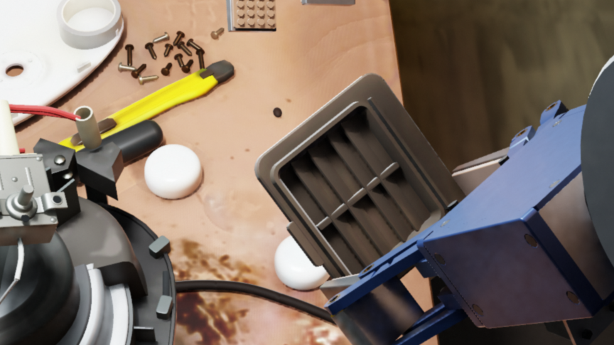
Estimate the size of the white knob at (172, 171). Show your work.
True size ~ 3.9 cm
Edge pixels: (144, 171), (201, 171)
Apparent size = 201 - 144 = 57 px
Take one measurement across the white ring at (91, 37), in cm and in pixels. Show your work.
True size ~ 4.5 cm
Edge pixels: (57, 24), (121, 13)
Apparent size = sqrt((121 - 57)**2 + (24 - 13)**2) = 65 px
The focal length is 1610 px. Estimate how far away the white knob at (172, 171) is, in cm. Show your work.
Distance = focal length * true size / apparent size = 1610 * 3.9 / 57 = 110.2 cm
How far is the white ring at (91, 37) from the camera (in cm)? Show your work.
Distance = focal length * true size / apparent size = 1610 * 4.5 / 65 = 111.5 cm
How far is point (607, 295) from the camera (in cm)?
51.3
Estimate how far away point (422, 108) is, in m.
2.018
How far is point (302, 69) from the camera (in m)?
1.164
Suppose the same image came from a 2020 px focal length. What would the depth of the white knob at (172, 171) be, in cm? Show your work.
Distance = focal length * true size / apparent size = 2020 * 3.9 / 57 = 138.2 cm
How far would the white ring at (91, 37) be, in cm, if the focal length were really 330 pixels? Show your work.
Distance = focal length * true size / apparent size = 330 * 4.5 / 65 = 22.8 cm
